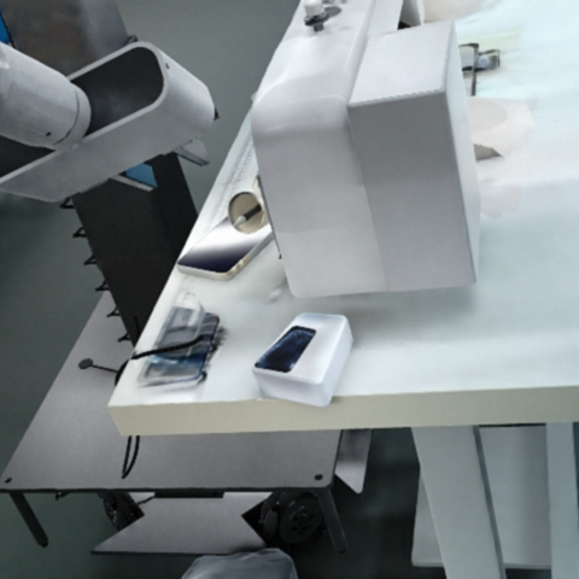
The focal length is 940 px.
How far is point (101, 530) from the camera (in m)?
1.813
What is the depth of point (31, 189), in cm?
68.8
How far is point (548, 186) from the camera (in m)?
0.929
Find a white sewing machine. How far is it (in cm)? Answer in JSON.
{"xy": [331, 132], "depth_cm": 74.4}
